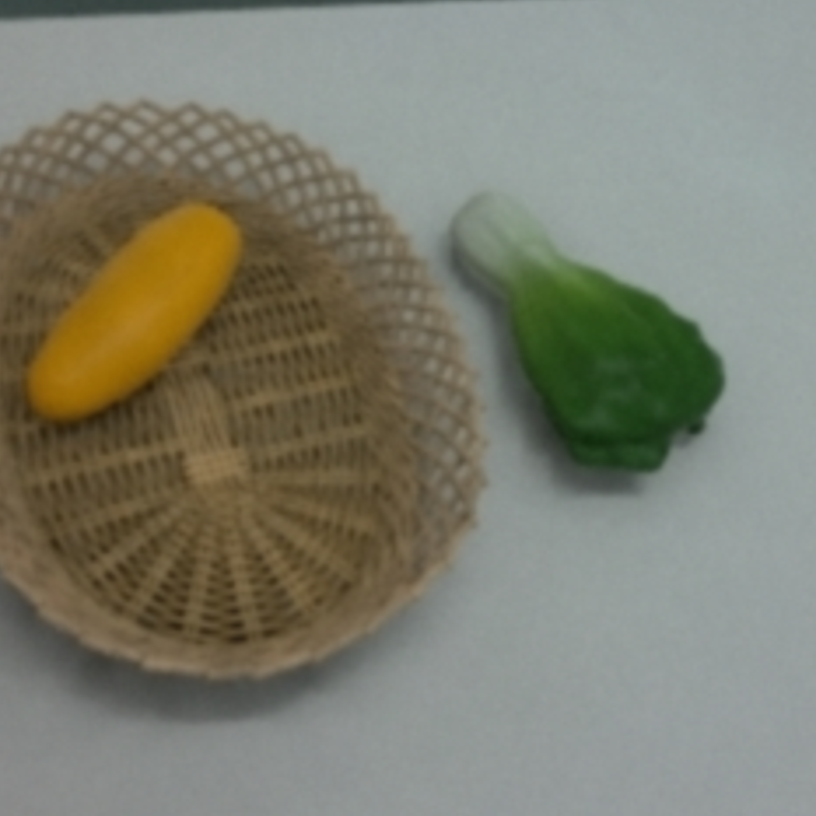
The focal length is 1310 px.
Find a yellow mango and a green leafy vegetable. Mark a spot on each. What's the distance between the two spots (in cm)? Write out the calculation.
Yellow mango: at (113, 316), depth ≈ 57.8 cm
Green leafy vegetable: at (576, 316), depth ≈ 63.3 cm
Difference in the image plane ≈ 21.0 cm
Depth difference = 63.3 - 57.8 = 5.5 cm
Distance = √(difference in the image plane² + depth difference²) = √(21.0² + 5.5²) = 21.7 cm
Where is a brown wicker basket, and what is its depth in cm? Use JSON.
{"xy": [250, 516], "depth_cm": 57.6}
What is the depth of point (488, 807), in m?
0.519
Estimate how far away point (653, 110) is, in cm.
84.2
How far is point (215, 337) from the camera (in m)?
0.639
